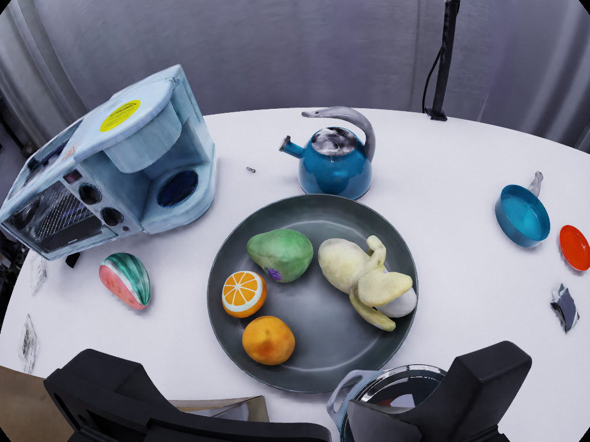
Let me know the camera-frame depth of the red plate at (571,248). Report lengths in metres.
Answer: It's 0.240 m away.
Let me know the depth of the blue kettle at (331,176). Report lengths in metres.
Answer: Its depth is about 0.335 m.
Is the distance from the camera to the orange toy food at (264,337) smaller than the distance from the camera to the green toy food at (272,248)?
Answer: yes
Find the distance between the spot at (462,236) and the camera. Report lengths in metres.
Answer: Looks like 0.306 m.
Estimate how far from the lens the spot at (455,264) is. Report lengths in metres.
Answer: It's roughly 0.286 m from the lens.
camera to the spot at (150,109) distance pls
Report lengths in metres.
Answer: I'd estimate 0.229 m.
